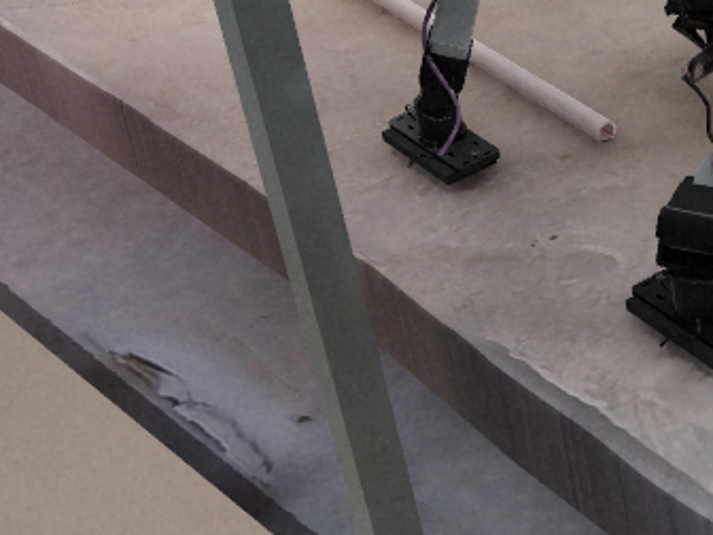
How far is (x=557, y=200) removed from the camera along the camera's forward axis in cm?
276.3

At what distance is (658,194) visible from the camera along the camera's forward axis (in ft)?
8.941

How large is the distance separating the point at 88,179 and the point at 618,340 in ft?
3.964

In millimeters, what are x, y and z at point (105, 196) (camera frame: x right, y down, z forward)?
(-398, -113, 3331)

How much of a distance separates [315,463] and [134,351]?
41.9 centimetres

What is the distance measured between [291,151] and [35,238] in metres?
1.294

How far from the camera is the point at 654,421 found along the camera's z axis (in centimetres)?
232.3

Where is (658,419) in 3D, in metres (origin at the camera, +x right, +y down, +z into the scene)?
(0.339, 0.170, 2.324)

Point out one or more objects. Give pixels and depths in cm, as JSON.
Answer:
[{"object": "long white pipe", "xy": [559, 100], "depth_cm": 293.1}]

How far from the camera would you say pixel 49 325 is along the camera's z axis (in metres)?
3.036

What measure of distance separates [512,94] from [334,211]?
99.2 centimetres

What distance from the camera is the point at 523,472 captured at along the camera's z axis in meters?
2.530

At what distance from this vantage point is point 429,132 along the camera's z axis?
9.393 ft

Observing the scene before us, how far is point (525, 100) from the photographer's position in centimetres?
301.3

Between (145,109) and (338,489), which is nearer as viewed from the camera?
(338,489)

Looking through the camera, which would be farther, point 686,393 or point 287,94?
point 686,393

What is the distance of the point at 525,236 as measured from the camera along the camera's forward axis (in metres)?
2.703

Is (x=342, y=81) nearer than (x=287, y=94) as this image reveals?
No
